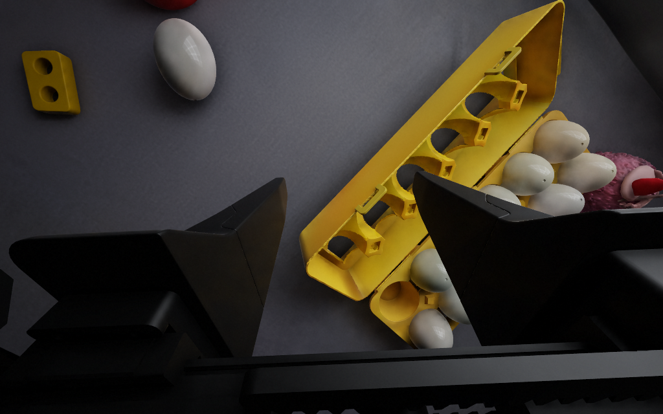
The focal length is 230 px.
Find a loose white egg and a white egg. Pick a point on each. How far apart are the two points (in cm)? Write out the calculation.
Loose white egg: pixel (198, 75), depth ≈ 17.1 cm
White egg: pixel (425, 335), depth ≈ 21.1 cm
Difference across the image ≈ 28.5 cm
Depth difference = 21.1 - 17.1 = 4.0 cm
Straight-line distance = √(difference across the image² + depth difference²) = √(28.5² + 4.0²) = 28.8 cm
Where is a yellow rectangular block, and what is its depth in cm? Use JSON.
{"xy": [36, 68], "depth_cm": 17.6}
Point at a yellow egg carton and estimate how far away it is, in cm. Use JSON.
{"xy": [379, 244], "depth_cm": 19.3}
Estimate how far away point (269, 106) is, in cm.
21.1
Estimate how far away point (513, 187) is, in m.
0.215
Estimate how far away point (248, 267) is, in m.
0.072
